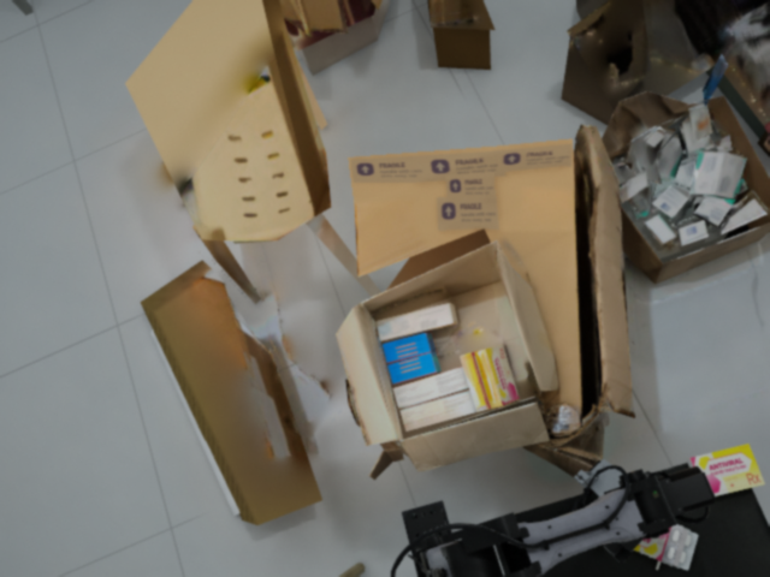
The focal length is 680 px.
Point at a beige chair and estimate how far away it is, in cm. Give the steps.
Location: (268, 176)
Edges: (176, 189), (319, 134)
Span in the image = sqrt((319 - 176)^2 + (189 - 134)^2) = 153 px
Actual span ≈ 35.0 cm
Depth = focal length * actual span / span in the image = 680 * 35.0 / 153 = 155.6 cm
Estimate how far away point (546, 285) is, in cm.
127.3
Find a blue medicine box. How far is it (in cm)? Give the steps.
Location: (400, 369)
Edges: (389, 375), (437, 361)
Span in the image = sqrt((437 - 389)^2 + (375 - 361)^2) = 50 px
Actual span ≈ 9.2 cm
Depth = focal length * actual span / span in the image = 680 * 9.2 / 50 = 125.1 cm
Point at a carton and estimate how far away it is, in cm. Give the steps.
Location: (597, 41)
Edges: (566, 57), (650, 64)
Span in the image = sqrt((650 - 566)^2 + (64 - 57)^2) = 84 px
Actual span ≈ 21.3 cm
Depth = focal length * actual span / span in the image = 680 * 21.3 / 84 = 172.4 cm
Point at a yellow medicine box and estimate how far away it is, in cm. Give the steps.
Location: (478, 385)
Edges: (467, 353), (482, 410)
Span in the image = sqrt((482 - 467)^2 + (410 - 353)^2) = 59 px
Actual span ≈ 10.5 cm
Depth = focal length * actual span / span in the image = 680 * 10.5 / 59 = 121.0 cm
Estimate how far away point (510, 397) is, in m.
1.229
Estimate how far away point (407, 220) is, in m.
1.336
